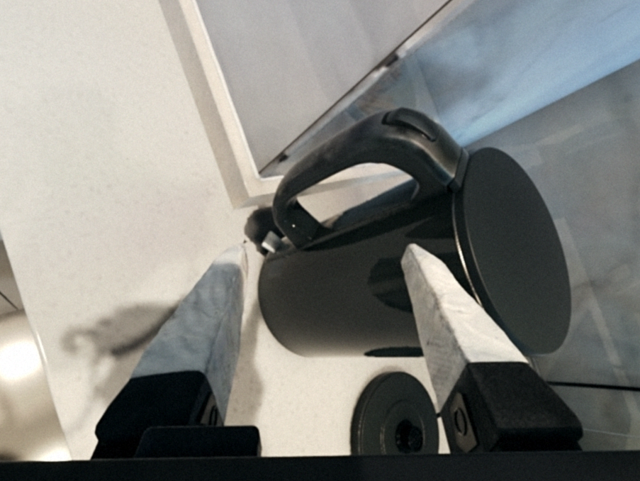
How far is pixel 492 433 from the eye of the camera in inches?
2.40

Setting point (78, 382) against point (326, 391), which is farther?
point (326, 391)

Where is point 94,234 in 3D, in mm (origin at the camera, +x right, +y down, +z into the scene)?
(-180, -5, 263)

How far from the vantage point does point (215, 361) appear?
0.247ft

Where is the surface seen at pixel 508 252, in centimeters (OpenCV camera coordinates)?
(10.5, 0.7, 18.6)

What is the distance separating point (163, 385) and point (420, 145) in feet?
0.497

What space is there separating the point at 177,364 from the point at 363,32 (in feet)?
0.694

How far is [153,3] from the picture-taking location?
350 mm

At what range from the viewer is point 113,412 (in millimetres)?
60

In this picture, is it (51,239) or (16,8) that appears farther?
(16,8)

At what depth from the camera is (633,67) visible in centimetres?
41.1

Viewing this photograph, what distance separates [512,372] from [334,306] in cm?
18.0

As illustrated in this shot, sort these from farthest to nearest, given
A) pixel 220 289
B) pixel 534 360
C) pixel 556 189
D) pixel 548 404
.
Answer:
pixel 534 360
pixel 556 189
pixel 220 289
pixel 548 404

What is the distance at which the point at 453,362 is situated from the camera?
7.8 centimetres

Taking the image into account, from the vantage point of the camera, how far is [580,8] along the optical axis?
0.212 m

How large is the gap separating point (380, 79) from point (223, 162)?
185 millimetres

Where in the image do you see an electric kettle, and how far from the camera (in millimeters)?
(302,306), 276 millimeters

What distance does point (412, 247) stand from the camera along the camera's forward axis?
0.119 metres
